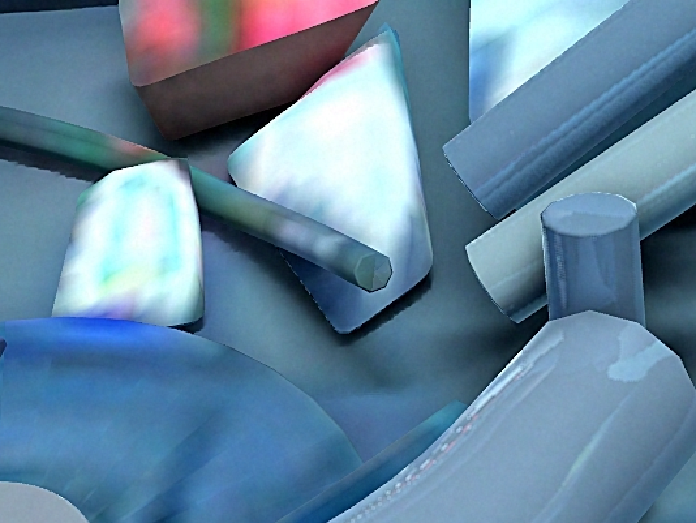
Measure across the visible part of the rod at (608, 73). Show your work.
True size ≈ 1.1 cm
Edge pixels: (581, 39), (637, 111)
Apparent size = sqrt((637 - 581)^2 + (111 - 39)^2) = 91 px
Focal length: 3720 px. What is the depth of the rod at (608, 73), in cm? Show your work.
Depth = focal length * true size / apparent size = 3720 * 1.1 / 91 = 45.0 cm
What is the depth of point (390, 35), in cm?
52.0
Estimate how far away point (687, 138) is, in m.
0.45
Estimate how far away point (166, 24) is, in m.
0.51
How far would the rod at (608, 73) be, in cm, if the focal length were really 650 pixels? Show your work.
Depth = focal length * true size / apparent size = 650 * 1.1 / 91 = 7.9 cm
